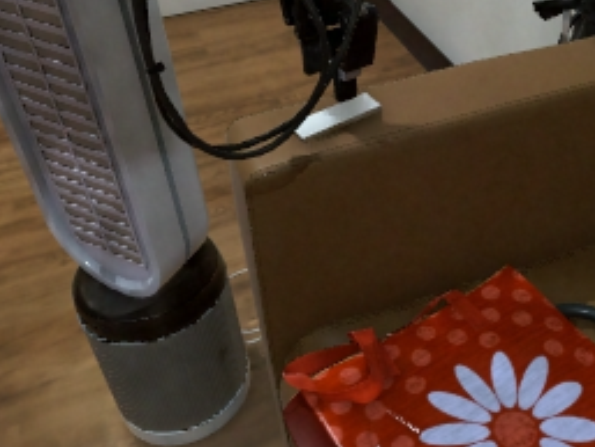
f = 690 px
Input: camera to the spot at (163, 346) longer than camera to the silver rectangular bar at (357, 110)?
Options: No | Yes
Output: Yes
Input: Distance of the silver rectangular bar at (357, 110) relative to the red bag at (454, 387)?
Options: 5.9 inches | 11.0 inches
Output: 11.0 inches
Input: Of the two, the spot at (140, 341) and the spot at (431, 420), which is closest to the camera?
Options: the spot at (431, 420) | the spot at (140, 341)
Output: the spot at (431, 420)
